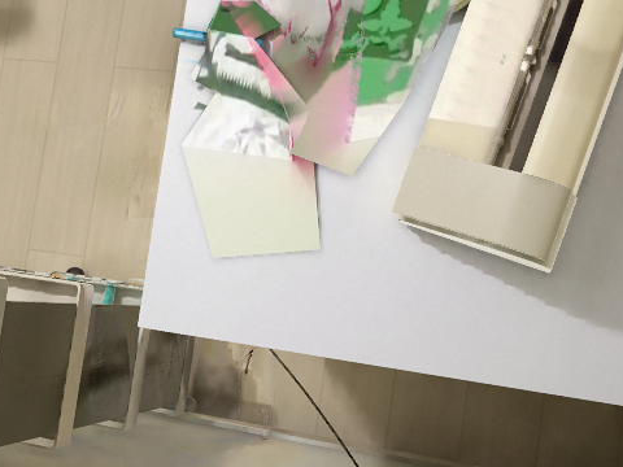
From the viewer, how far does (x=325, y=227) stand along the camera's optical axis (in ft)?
3.797

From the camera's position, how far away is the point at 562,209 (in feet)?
3.201

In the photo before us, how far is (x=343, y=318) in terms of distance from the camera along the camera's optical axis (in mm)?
1140

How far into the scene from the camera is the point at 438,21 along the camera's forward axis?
3.662 ft

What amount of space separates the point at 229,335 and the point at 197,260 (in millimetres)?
112

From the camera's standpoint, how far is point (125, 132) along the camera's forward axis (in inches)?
80.99

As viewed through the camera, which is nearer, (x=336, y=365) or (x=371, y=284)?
(x=371, y=284)

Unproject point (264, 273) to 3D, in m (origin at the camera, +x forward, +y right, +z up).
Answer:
(1.171, -0.063, -0.053)

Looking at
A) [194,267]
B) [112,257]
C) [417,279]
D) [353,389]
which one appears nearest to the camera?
[417,279]

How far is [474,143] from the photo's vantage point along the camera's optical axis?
3.566ft

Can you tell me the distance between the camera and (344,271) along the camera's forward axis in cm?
114.5

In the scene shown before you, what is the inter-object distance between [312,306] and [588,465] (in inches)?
34.87

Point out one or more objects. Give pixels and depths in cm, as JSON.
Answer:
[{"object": "white cutting machine", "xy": [545, 127], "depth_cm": 98.0}, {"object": "white card offcut", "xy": [244, 192], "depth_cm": 118.3}]

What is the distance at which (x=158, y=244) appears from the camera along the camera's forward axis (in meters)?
1.211

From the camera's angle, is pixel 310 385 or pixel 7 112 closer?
pixel 310 385

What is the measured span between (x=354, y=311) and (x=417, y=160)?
21.6cm

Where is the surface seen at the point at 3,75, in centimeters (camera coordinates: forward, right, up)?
(215.1, -76.0, 38.9)

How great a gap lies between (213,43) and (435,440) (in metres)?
1.005
